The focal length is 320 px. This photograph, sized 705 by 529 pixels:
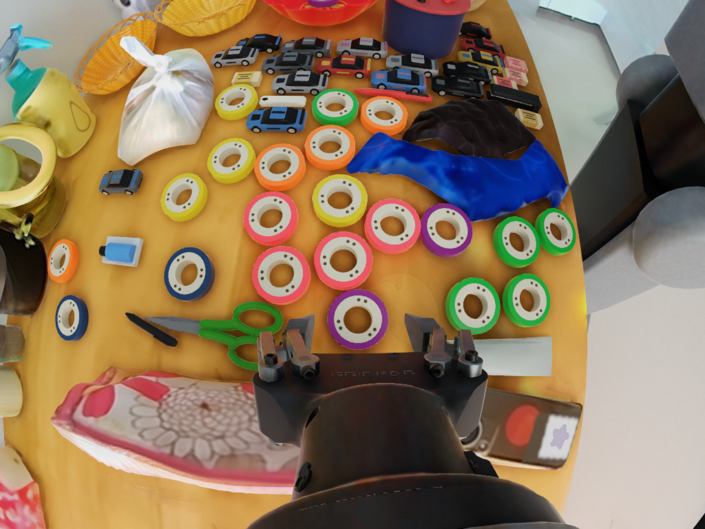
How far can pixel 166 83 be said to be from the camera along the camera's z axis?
0.279 metres

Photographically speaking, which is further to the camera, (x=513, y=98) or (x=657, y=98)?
(x=513, y=98)

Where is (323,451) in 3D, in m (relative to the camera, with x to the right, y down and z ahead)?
(-0.007, 0.043, 0.066)

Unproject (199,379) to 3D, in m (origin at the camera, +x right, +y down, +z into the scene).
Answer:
(-0.137, 0.103, 0.256)

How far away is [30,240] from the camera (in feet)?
0.840

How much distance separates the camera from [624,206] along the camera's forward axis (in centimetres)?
26.3

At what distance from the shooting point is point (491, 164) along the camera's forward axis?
0.309m

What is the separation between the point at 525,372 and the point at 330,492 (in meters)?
0.291

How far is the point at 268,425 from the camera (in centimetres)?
11.0

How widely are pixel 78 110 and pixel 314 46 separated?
1.118ft

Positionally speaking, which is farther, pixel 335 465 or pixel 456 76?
pixel 456 76

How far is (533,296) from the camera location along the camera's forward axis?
29.4 cm

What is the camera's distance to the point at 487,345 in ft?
0.866

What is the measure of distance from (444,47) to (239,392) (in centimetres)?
46.8

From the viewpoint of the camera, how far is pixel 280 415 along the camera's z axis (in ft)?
0.338

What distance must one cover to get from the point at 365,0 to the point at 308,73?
0.215 metres

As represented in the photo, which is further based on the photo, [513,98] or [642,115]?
[513,98]
